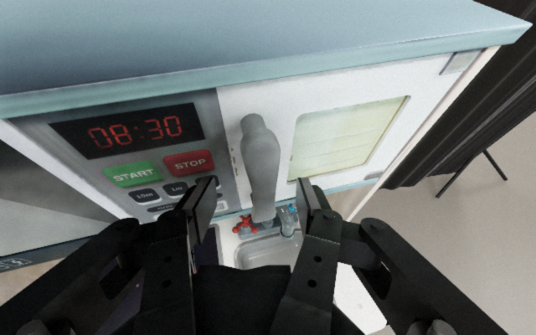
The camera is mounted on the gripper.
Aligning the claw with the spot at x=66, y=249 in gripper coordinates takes 15.7 cm to the left and 6.2 cm down.
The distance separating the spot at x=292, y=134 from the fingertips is 4.4 cm.
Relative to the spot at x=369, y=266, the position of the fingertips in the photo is higher.
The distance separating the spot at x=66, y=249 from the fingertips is 17.0 cm.
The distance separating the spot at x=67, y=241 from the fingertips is 15.7 cm.
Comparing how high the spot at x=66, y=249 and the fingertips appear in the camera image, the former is lower.
